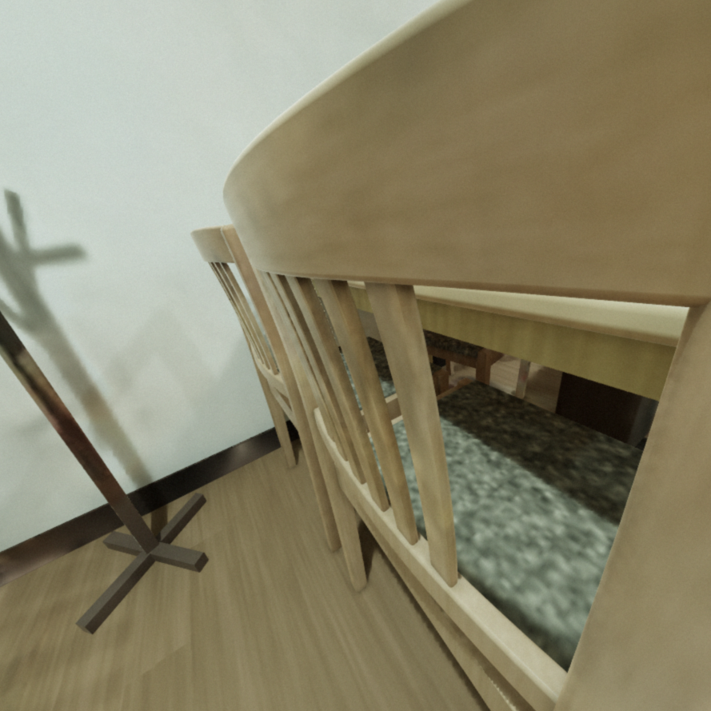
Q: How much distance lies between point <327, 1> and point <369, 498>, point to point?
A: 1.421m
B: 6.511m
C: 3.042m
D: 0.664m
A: A
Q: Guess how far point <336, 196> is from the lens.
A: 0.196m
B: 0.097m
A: B
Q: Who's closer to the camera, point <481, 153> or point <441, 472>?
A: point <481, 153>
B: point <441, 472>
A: A
